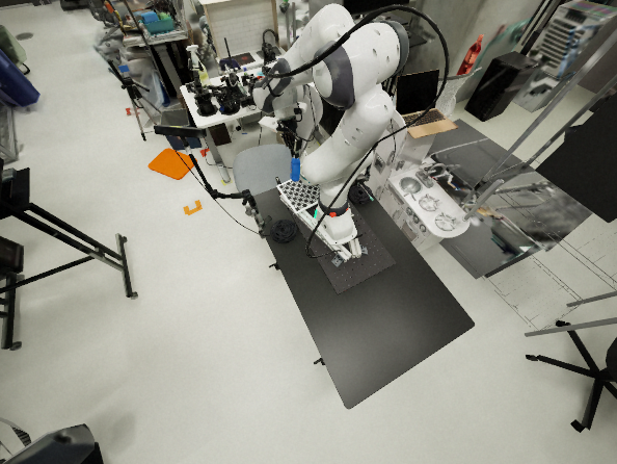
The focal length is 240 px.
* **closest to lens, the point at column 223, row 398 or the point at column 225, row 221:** point at column 223, row 398
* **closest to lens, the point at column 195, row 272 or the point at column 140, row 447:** point at column 140, row 447
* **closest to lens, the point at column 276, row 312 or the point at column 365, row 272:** point at column 365, row 272
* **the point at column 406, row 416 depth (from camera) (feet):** 4.5
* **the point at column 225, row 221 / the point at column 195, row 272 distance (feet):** 1.6
